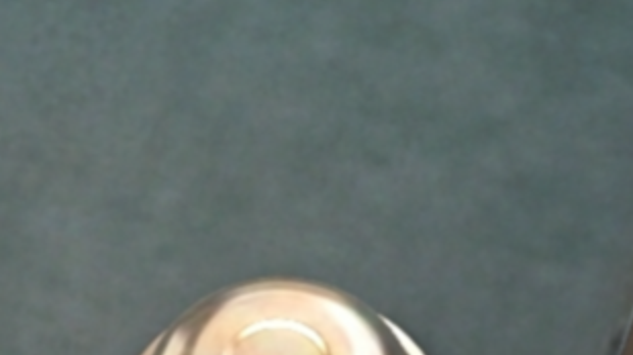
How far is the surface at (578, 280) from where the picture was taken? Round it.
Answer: approximately 4 feet
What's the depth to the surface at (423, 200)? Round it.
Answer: approximately 4 feet
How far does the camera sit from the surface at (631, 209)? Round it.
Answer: approximately 4 feet
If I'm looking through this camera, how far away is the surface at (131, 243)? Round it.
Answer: approximately 4 feet
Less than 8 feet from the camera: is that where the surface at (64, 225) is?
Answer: yes
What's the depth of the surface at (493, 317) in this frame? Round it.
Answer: approximately 4 feet
